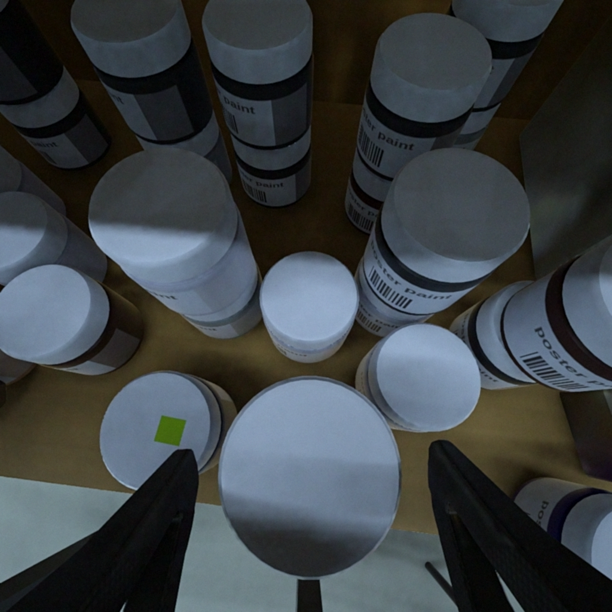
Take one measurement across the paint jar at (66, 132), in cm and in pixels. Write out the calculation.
Actual size ≈ 4.6 cm
Opposite edges: (38, 151), (96, 113)
Size in pixels = √((96 - 38)² + (151 - 113)²) = 69 px
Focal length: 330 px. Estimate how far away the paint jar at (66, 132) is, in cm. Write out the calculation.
Distance from the camera = focal length × actual size / size in pixels = 330 × 4.6 / 69 = 22.0 cm
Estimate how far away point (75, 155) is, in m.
0.224
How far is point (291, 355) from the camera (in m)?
0.180
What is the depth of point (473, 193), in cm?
10.8
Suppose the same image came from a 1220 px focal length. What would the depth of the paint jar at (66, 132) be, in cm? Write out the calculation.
Distance from the camera = focal length × actual size / size in pixels = 1220 × 4.6 / 69 = 81.3 cm
